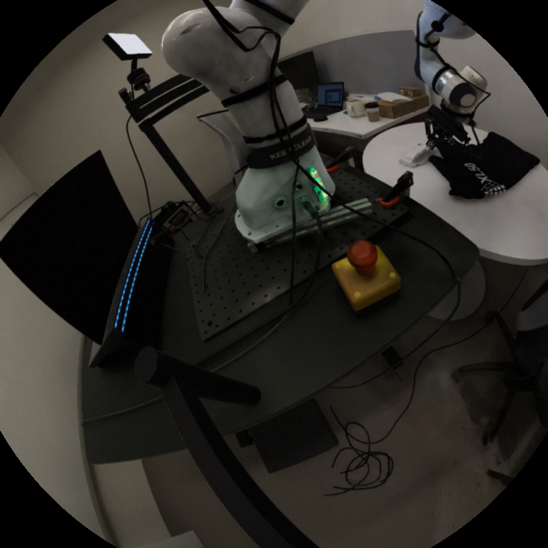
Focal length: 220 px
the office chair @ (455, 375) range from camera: 27 inches
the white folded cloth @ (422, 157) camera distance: 23 inches
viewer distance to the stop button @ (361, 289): 10 inches
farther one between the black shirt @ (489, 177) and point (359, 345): the black shirt @ (489, 177)
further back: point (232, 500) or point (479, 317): point (479, 317)
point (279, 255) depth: 16 inches
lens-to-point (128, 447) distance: 11 inches
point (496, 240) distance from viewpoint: 13 inches
